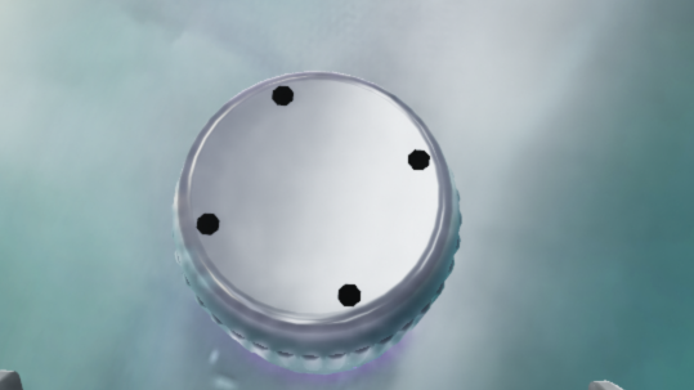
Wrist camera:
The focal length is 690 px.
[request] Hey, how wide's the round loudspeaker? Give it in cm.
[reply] roughly 5.6 centimeters
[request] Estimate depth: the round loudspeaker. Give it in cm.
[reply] Around 12.8 centimeters.
